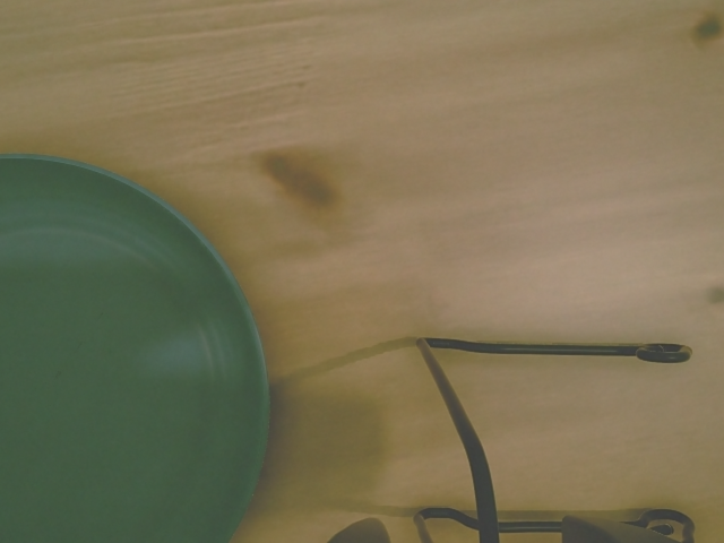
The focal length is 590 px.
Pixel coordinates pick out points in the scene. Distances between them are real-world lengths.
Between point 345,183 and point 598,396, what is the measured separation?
0.15 meters

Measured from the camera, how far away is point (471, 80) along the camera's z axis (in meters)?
0.27

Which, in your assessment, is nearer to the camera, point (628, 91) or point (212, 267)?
point (212, 267)

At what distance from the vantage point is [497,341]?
26.3 cm

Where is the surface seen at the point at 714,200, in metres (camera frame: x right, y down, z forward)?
(0.158, -0.032, 0.267)

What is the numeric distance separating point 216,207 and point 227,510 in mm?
126

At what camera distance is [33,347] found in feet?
0.82

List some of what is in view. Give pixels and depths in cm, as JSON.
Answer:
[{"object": "black wire rack", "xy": [473, 448], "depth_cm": 14.2}]

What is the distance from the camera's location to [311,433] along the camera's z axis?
0.851 feet

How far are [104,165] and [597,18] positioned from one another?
0.23m

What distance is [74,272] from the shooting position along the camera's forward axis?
0.25 meters

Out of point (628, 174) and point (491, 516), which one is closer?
point (491, 516)

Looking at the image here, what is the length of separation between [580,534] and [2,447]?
0.766ft

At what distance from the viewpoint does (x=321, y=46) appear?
0.26 meters

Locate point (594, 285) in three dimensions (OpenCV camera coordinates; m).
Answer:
(0.103, 0.006, 0.265)

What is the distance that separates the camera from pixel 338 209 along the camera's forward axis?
26.2cm

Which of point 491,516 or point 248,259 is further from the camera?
point 248,259

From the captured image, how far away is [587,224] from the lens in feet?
0.87
